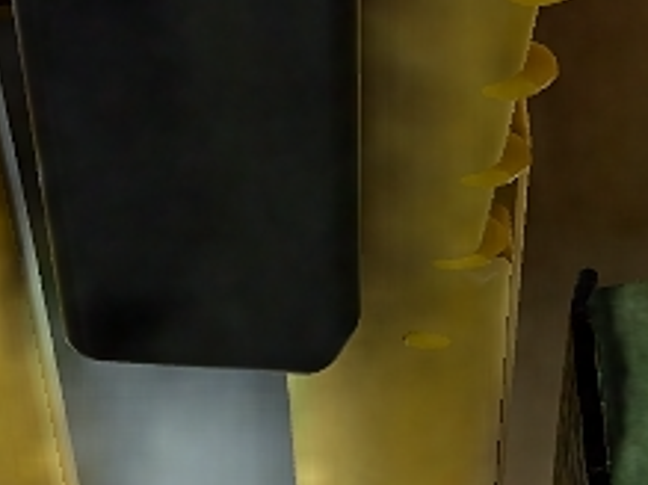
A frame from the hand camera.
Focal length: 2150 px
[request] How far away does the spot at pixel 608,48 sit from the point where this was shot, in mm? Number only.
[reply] 113
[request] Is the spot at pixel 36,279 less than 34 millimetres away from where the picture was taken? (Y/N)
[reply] N
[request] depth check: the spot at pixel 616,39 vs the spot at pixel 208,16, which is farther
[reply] spot at pixel 616,39
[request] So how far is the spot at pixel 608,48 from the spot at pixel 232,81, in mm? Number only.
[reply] 47
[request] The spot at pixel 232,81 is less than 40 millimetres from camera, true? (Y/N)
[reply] N
